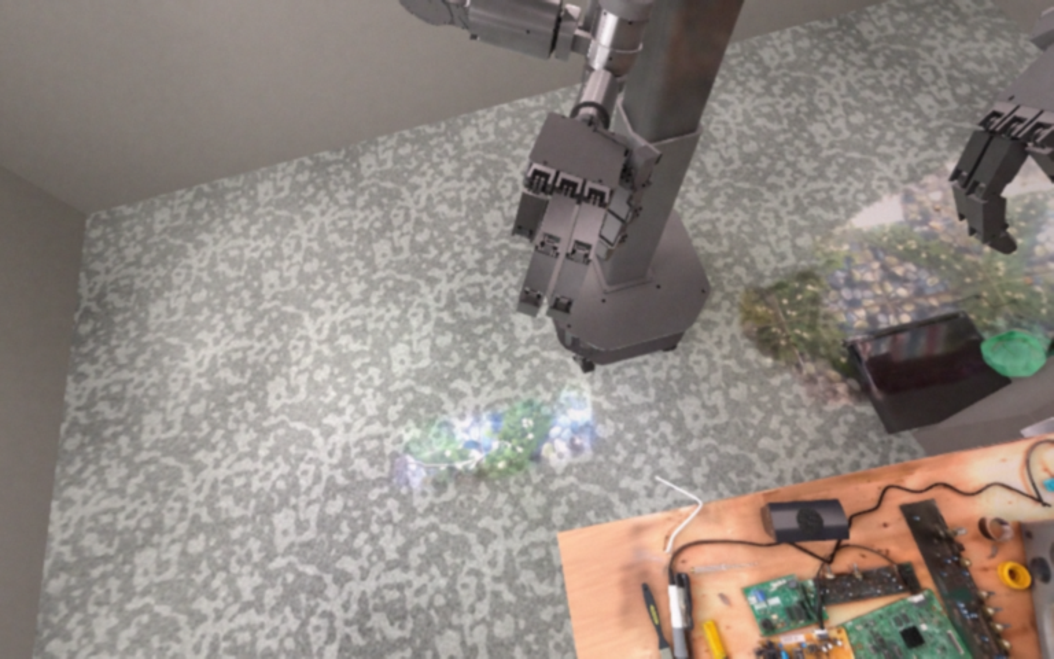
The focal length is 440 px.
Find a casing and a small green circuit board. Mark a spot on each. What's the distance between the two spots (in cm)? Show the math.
Casing: at (795, 515), depth ~ 82.0 cm
Small green circuit board: at (799, 607), depth ~ 81.7 cm
Gap in the image plane ~ 17.1 cm
Depth gap = 82.0 - 81.7 = 0.3 cm
Distance = sqrt(gap in the image plane**2 + depth gap**2) = sqrt(17.1**2 + 0.3**2) = 17.1 cm
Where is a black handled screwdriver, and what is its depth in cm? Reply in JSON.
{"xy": [681, 585], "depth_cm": 83.2}
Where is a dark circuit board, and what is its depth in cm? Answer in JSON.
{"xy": [957, 578], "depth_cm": 81.8}
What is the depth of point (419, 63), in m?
2.006
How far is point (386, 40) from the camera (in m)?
1.875
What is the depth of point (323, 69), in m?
1.916
